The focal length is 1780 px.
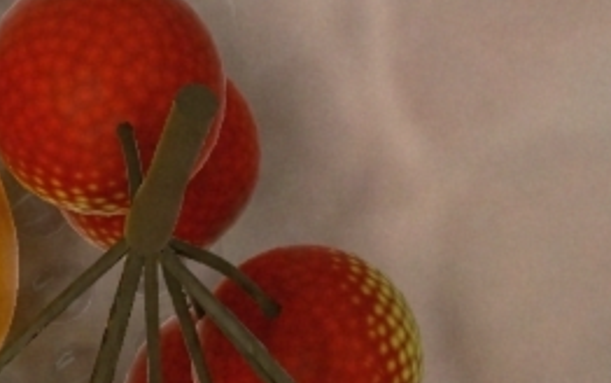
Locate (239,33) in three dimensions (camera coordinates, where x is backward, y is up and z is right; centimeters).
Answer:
(-32.1, 2.8, -1.2)

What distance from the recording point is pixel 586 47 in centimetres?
22.3

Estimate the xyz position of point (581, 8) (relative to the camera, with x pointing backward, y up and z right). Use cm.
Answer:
(-22.0, 2.2, 3.4)

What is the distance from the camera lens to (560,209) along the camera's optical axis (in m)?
0.245

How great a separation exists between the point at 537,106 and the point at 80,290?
0.068 metres

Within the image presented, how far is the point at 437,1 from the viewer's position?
254 millimetres

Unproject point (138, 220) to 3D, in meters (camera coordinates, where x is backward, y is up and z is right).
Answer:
(-0.236, -0.004, -0.022)

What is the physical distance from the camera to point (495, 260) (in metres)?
0.268

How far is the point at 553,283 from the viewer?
255 mm

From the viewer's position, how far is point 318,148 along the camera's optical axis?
1.061 feet

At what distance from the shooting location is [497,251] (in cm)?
26.7

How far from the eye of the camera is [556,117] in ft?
0.777

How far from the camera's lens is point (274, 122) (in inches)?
12.91
